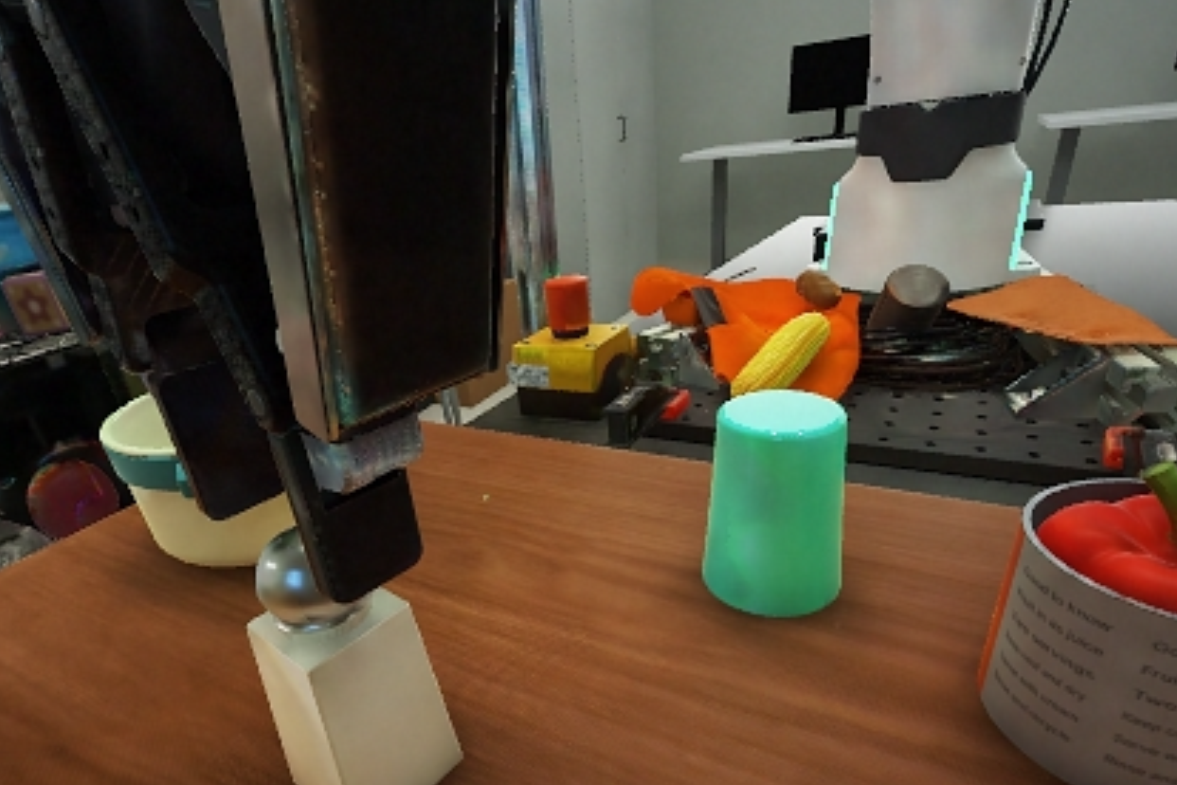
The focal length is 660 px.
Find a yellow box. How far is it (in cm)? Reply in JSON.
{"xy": [570, 385], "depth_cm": 51.3}
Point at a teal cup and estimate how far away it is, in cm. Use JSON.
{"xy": [777, 445], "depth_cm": 20.0}
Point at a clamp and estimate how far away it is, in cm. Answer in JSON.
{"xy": [646, 402], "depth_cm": 44.7}
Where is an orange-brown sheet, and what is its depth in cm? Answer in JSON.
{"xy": [1039, 314], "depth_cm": 45.3}
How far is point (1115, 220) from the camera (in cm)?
100.7
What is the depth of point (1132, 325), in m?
0.40
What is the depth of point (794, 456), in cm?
20.0
